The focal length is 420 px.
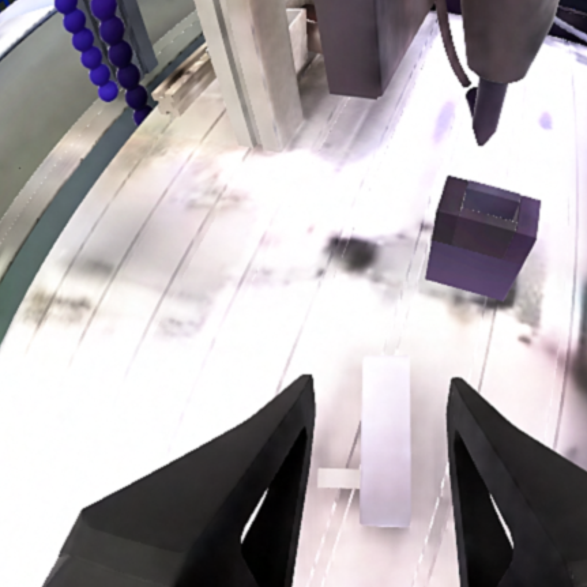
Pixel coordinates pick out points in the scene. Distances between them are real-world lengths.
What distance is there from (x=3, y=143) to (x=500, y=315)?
1.701ft

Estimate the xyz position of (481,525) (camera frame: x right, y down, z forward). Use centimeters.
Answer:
(4.2, 5.6, 8.2)

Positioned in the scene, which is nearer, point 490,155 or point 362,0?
point 362,0

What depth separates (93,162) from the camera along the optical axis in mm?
318

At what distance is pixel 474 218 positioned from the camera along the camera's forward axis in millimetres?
130

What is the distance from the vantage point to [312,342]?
0.175m

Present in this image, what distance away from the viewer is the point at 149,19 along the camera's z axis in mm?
460

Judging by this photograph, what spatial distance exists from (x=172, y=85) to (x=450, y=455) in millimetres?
278

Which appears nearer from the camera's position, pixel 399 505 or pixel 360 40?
pixel 360 40

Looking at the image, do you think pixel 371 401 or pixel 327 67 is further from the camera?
pixel 371 401

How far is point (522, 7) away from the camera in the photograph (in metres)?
0.061

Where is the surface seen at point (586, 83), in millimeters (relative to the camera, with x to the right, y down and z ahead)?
(203, -154, 222)

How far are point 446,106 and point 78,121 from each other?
33.3 centimetres

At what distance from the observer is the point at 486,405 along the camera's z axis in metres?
0.084

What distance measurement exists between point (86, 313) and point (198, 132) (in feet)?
0.427

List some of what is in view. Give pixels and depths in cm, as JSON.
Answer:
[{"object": "white plug housing", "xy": [392, 480], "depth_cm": 10.9}, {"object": "small dark fixture", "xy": [488, 236], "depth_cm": 13.4}]

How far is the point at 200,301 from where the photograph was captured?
195 mm

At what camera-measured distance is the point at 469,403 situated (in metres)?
0.086
